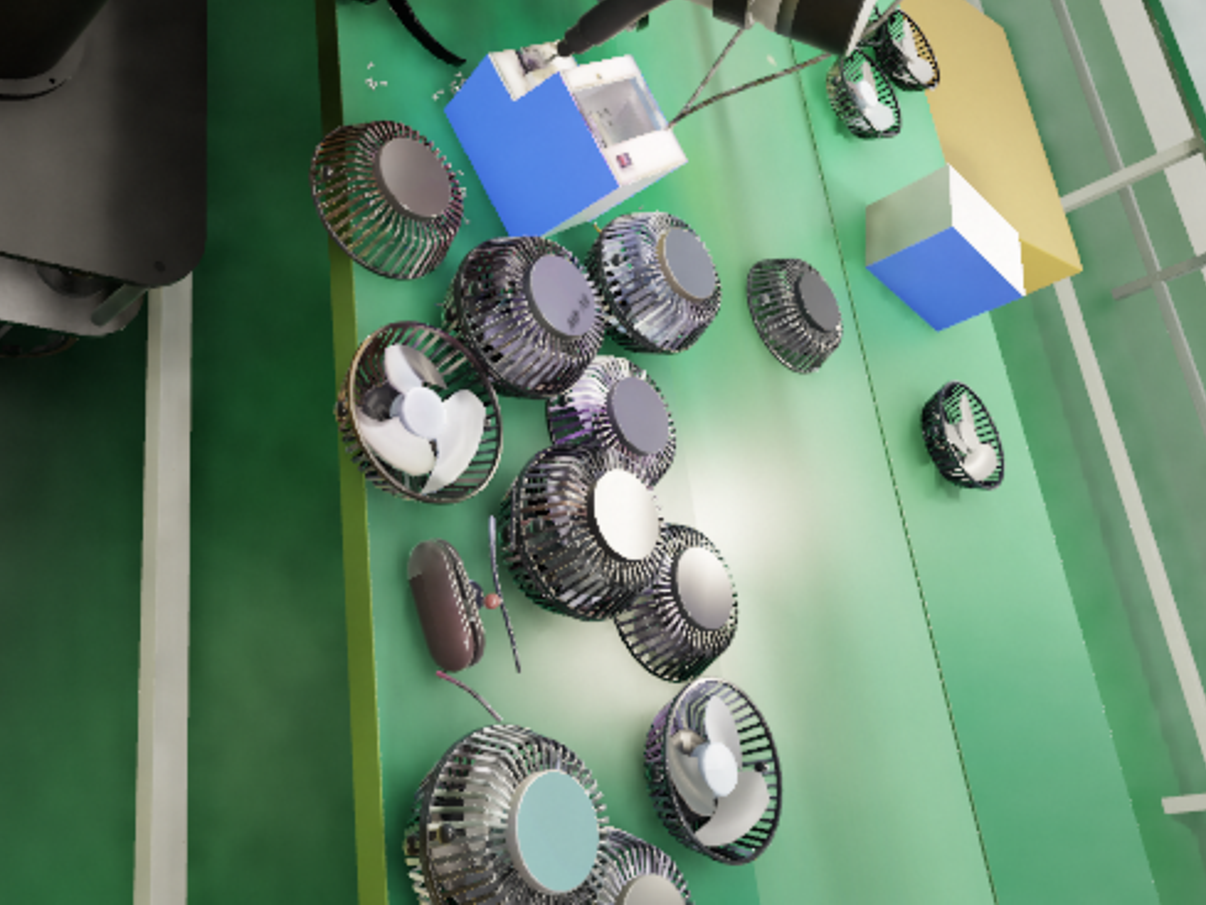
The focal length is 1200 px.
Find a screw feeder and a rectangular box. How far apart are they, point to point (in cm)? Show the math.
Screw feeder: at (558, 112), depth ≈ 105.9 cm
Rectangular box: at (977, 267), depth ≈ 157.4 cm
Gap across the image ≈ 56.5 cm
Depth gap = 157.4 - 105.9 = 51.5 cm
Total distance = √(gap across the image² + depth gap²) = √(56.5² + 51.5²) = 76.4 cm
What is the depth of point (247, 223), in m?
1.876
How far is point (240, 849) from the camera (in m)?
1.497
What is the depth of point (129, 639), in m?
1.501
